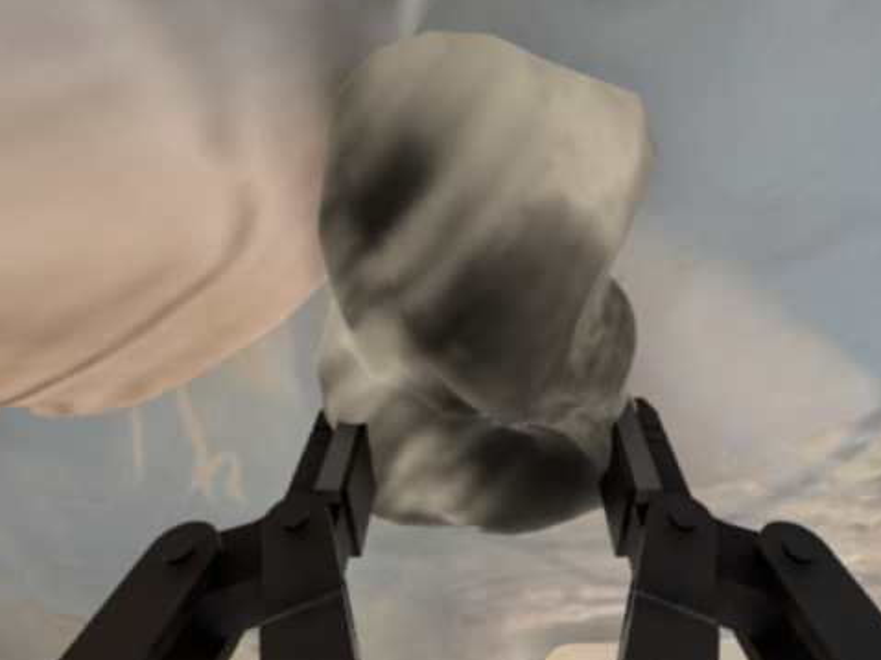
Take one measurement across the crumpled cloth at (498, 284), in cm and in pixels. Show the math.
Actual span ≈ 5.7 cm
Opposite edges: (326, 270), (626, 295)
Apparent span = √((626 - 326)² + (295 - 270)²) = 301 px
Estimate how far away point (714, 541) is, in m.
0.091
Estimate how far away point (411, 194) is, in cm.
7.7
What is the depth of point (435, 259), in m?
0.079
